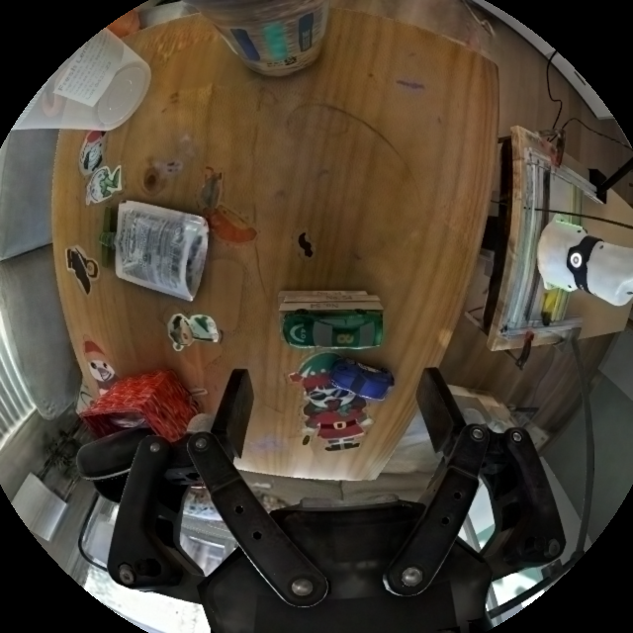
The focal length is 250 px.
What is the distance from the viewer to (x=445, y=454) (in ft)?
0.273

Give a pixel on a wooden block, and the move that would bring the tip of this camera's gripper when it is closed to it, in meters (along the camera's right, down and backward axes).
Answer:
[304, 298], offset (-0.020, -0.041, -0.066)

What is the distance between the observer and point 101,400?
0.656 feet

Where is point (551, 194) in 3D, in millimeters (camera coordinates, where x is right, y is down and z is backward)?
(568, -295, -349)

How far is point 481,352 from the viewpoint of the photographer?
4.469 feet

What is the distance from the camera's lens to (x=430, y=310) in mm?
223

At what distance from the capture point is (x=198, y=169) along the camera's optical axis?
168 mm

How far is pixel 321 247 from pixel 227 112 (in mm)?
148

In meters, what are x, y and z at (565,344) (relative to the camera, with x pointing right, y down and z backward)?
(0.824, 0.093, -0.517)

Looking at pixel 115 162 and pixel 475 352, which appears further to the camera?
pixel 475 352

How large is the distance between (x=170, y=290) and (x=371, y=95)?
0.803ft

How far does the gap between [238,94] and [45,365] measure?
4.502ft

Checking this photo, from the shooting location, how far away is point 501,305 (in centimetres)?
50.6

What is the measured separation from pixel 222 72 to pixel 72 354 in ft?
4.671

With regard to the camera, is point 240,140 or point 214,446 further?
point 240,140

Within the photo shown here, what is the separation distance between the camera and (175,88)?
13.0cm

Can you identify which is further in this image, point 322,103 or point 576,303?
point 576,303

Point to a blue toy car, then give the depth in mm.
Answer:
(359,373), 229 mm

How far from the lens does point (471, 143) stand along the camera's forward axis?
155mm
